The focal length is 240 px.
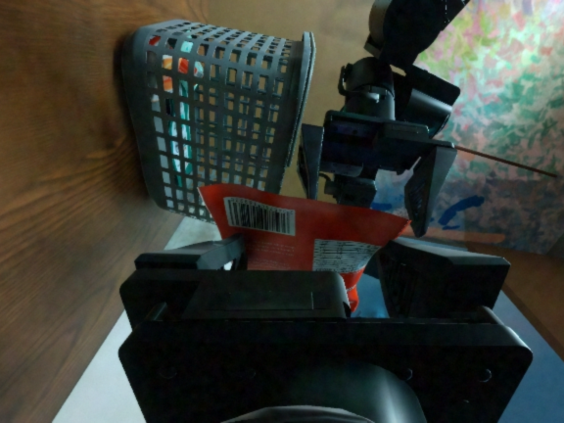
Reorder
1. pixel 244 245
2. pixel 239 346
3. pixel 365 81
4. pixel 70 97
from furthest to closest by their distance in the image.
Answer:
1. pixel 70 97
2. pixel 365 81
3. pixel 244 245
4. pixel 239 346

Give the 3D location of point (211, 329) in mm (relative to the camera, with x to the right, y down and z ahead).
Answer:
(-17, 29, 63)

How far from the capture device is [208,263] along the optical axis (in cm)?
9.7

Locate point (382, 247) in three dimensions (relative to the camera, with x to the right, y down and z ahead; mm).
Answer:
(61, 21, 139)

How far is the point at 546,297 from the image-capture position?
2.782 ft

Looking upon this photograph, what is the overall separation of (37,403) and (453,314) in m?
0.530

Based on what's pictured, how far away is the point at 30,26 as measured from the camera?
0.261m

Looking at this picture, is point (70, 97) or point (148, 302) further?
point (70, 97)

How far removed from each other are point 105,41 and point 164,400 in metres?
0.450

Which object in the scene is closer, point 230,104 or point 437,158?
point 437,158

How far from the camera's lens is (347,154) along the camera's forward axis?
0.248 meters

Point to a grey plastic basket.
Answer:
(154, 153)

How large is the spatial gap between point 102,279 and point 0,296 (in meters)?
0.177

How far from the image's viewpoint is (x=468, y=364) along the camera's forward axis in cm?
5.5

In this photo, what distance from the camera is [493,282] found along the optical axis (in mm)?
78

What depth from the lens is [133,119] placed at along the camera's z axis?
437 millimetres

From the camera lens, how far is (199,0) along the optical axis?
63.7 cm

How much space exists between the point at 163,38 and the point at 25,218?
286 millimetres
